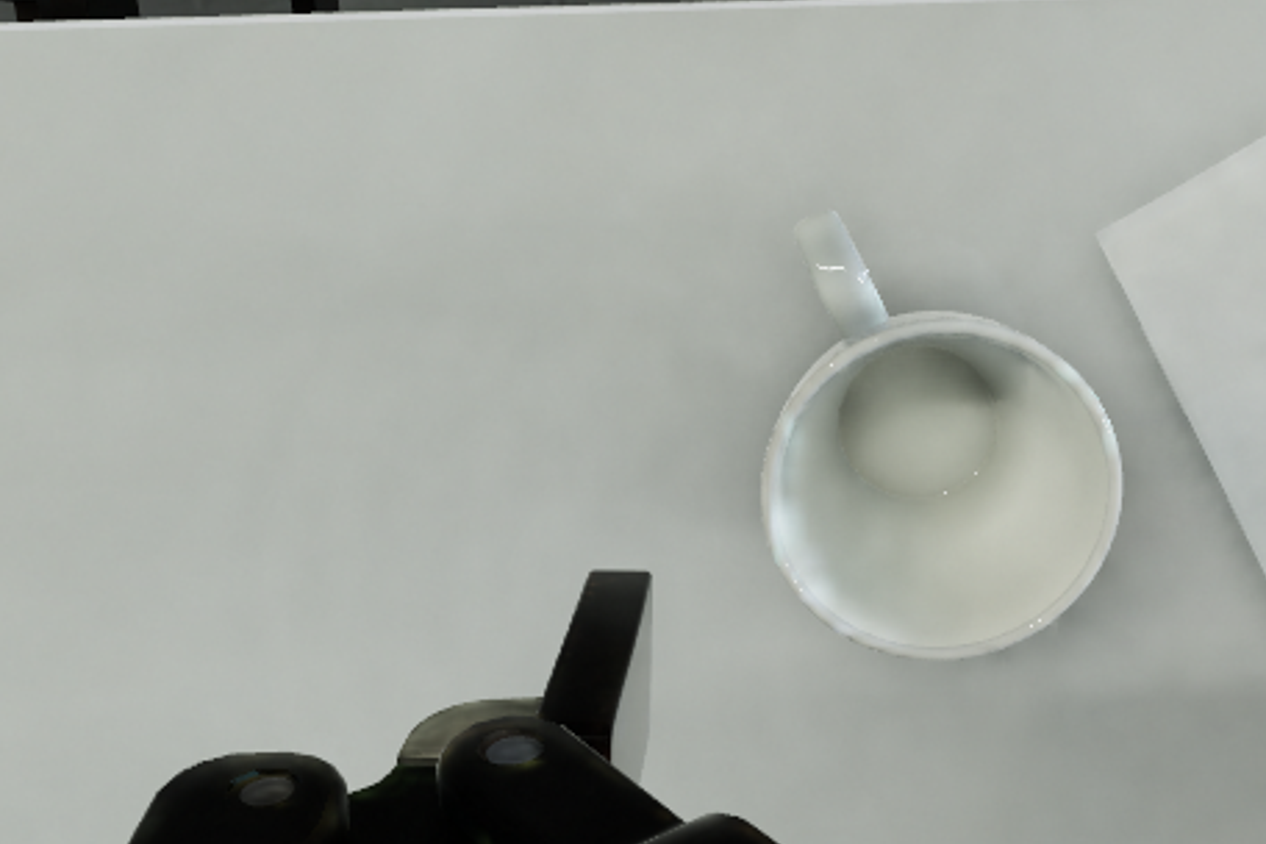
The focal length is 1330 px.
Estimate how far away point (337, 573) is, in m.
0.287
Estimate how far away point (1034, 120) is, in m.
0.263
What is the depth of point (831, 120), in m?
0.262
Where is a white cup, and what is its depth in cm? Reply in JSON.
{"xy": [956, 478], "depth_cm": 27.7}
